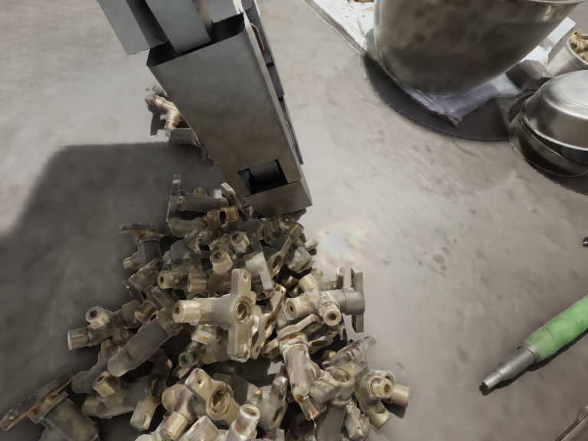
Give the depth of the valve seen at [305, 305] relative to the camera. -> 162 mm
Length of the straight line joining the spot at [155, 242] and the valve seen at [305, 305]? -> 108 mm
Estimate the camera's range to the spot at [314, 387]. -> 131 mm
Tell me the distance between the camera and the spot at [21, 374]. -> 169 mm
Now find how far the spot at [68, 66] is from the spot at [314, 387]. -> 369 mm
